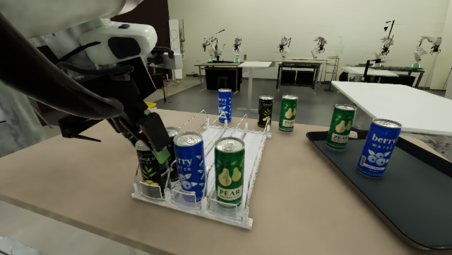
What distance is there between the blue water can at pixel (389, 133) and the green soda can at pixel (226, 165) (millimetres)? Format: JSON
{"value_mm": 356}
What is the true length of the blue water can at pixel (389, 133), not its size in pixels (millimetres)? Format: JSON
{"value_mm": 137}
